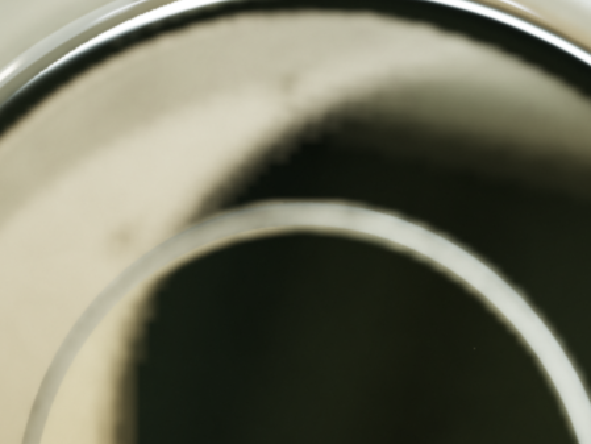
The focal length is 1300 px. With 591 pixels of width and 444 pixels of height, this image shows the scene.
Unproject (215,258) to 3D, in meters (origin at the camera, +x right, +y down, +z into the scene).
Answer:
(-0.014, 0.007, 0.237)

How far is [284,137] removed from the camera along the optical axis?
23.5 cm

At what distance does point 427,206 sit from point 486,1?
3.7 centimetres

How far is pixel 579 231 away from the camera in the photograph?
0.705ft

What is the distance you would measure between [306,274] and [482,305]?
0.032 m

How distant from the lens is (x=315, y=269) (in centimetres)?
23.0

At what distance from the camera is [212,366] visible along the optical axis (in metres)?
0.236

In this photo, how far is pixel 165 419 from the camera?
239 millimetres

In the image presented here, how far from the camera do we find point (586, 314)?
0.214m

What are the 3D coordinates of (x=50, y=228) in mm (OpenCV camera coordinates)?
(-46, 1, 250)

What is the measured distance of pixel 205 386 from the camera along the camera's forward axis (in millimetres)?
236

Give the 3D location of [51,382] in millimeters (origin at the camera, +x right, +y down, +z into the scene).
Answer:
(-45, 30, 248)

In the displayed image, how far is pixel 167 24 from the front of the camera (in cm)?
24.3

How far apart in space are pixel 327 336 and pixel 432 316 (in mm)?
19

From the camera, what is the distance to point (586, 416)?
21.3cm
